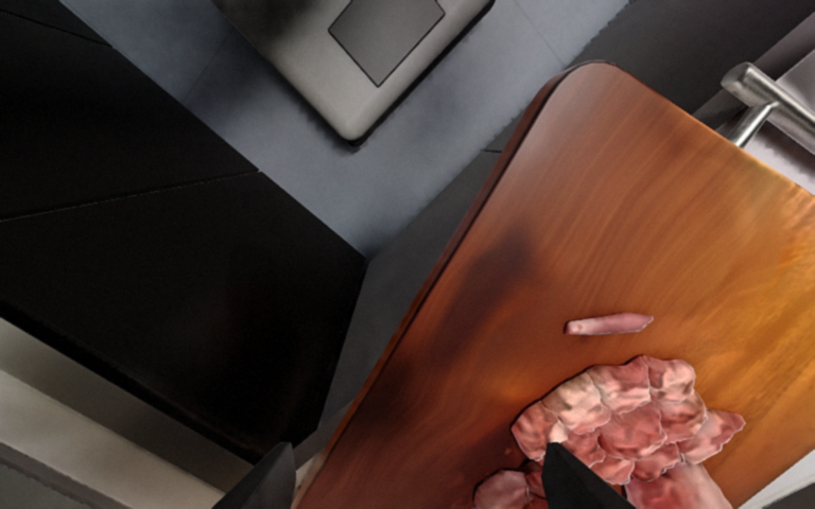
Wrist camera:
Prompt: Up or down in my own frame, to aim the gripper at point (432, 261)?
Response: down

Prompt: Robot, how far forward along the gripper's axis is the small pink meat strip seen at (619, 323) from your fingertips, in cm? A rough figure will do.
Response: 10 cm

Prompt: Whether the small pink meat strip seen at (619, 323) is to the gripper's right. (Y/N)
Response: Y

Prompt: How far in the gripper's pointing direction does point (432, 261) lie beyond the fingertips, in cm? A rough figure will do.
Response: 43 cm

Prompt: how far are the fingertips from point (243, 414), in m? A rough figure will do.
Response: 0.33 m

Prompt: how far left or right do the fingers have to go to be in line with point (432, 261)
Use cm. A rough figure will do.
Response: 4 cm to the right

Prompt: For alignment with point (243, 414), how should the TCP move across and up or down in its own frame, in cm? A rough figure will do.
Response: 18 cm to the left; 19 cm down

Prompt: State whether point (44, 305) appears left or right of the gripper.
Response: left

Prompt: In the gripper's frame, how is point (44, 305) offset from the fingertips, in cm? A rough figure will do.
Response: 33 cm to the left; 6 cm down; 19 cm forward

